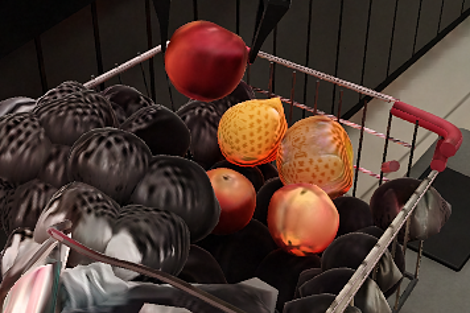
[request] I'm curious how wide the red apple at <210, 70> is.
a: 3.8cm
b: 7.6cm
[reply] b: 7.6cm
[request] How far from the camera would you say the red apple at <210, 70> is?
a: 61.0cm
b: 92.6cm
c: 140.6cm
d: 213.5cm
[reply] b: 92.6cm
